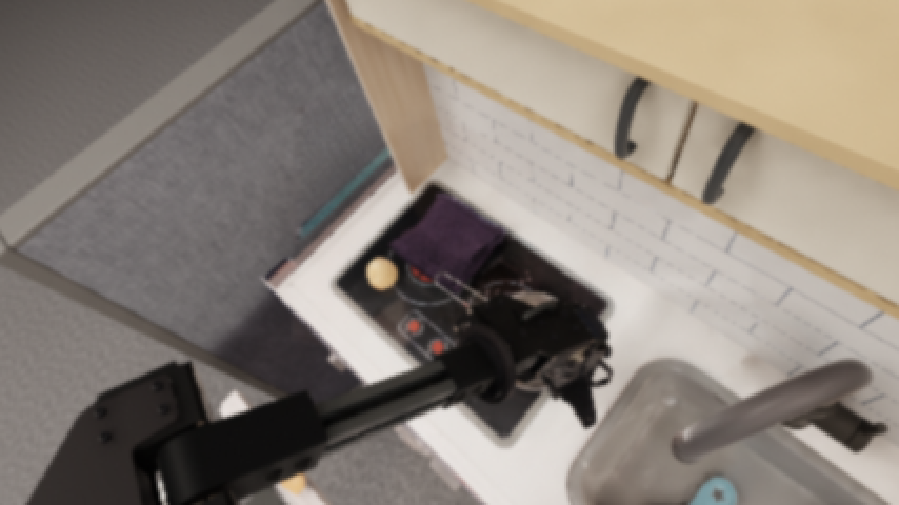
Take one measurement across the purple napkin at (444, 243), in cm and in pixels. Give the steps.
Real size ≈ 10.0 cm
Edge pixels: (419, 273), (474, 210)
Size in the image = sqrt((474 - 419)^2 + (273 - 210)^2) = 84 px
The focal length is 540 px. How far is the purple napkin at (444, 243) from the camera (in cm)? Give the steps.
Depth = focal length * real size / size in the image = 540 * 10.0 / 84 = 64.3 cm
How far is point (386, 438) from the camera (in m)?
1.164
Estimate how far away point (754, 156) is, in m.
0.266
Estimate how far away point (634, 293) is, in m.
0.594
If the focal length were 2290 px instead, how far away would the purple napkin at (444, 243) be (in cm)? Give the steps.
Depth = focal length * real size / size in the image = 2290 * 10.0 / 84 = 272.6 cm
